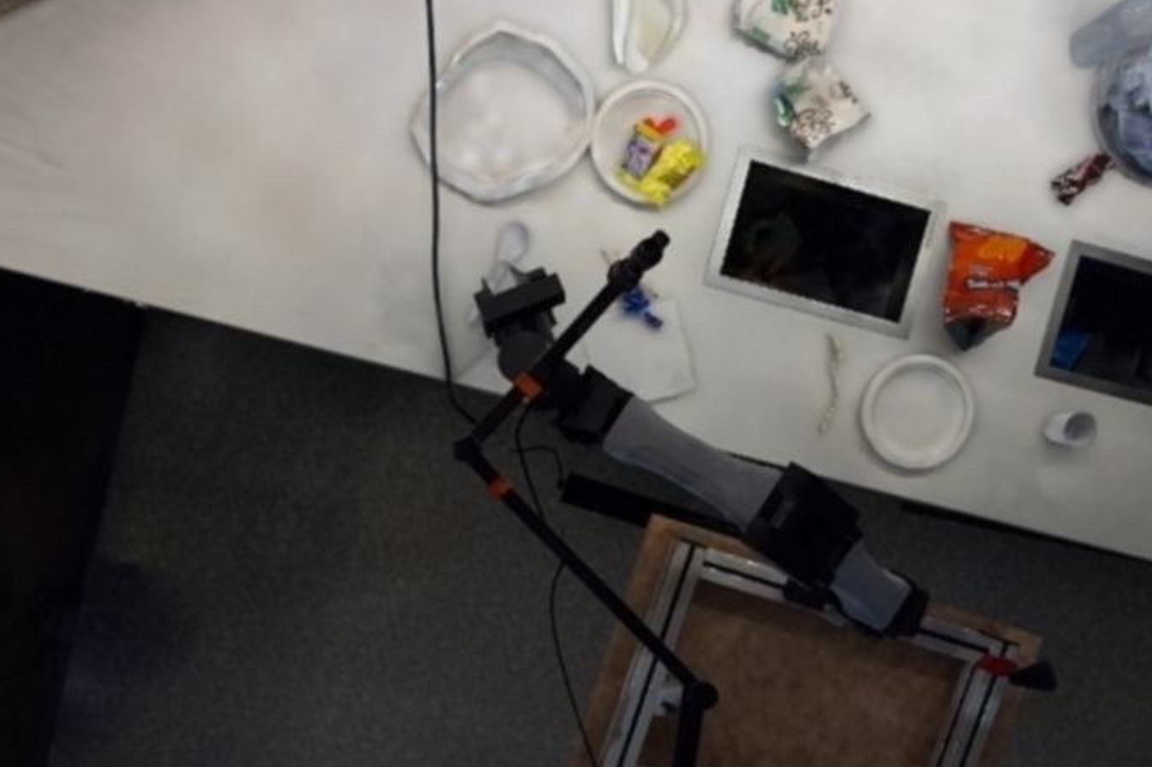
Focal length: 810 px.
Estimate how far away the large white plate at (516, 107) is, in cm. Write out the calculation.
Physical span ≈ 19.6 cm
Opposite edges: (516, 25), (516, 192)
Span in the image = 192 - 25 = 167 px
Distance from the camera = focal length * physical span / span in the image = 810 * 19.6 / 167 = 95.1 cm
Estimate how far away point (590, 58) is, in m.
1.035
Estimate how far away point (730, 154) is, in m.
1.054
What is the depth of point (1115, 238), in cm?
109.0
